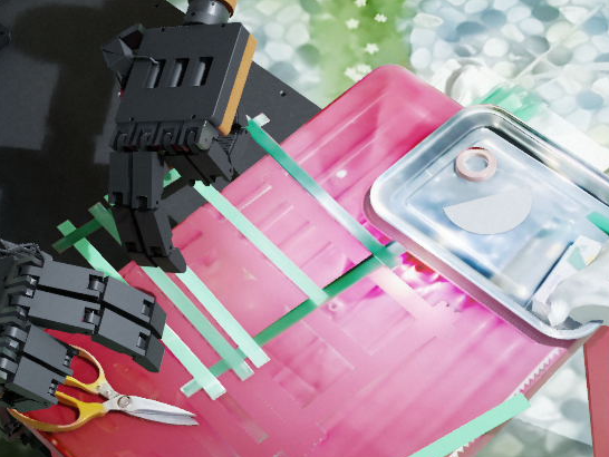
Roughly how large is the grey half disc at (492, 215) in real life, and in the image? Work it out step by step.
Physical span ≈ 8.8 cm
Opposite edges: (455, 225), (531, 205)
Span in pixels = √((531 - 455)² + (225 - 205)²) = 79 px
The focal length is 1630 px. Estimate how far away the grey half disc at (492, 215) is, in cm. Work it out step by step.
Depth = focal length × physical span / span in pixels = 1630 × 8.8 / 79 = 181.6 cm
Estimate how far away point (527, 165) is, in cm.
183.2
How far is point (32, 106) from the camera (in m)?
2.054
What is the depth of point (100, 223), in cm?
181.7
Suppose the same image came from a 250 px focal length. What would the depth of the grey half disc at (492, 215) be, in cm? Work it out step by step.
Depth = focal length × physical span / span in pixels = 250 × 8.8 / 79 = 27.8 cm
